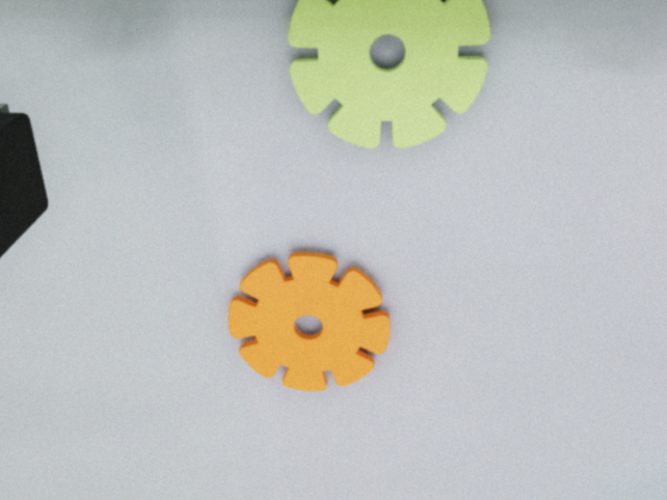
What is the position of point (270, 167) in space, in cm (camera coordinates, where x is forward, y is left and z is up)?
(12.3, 1.1, 1.5)

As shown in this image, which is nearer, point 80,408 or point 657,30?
point 657,30

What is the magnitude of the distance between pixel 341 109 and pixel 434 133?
0.054ft

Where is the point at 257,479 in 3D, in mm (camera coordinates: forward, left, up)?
(160, 18, -55)

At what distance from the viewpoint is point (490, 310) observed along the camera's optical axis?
0.439 feet

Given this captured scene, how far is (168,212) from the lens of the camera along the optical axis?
0.422 ft

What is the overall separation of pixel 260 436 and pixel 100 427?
0.038 meters

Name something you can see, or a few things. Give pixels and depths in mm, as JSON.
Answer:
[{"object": "orange snowflake block", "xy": [297, 350], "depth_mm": 138}, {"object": "lime green snowflake block", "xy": [323, 76], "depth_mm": 112}]

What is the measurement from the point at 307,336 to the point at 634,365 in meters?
0.066

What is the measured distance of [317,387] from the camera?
0.142m

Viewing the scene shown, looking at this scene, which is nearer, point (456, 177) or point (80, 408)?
point (456, 177)

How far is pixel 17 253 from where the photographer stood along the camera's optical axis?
0.136m

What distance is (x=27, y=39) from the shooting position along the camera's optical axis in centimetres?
11.6

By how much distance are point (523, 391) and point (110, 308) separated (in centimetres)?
8.8

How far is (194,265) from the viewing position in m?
0.134

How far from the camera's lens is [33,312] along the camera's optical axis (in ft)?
0.468

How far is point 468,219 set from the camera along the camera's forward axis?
0.410ft
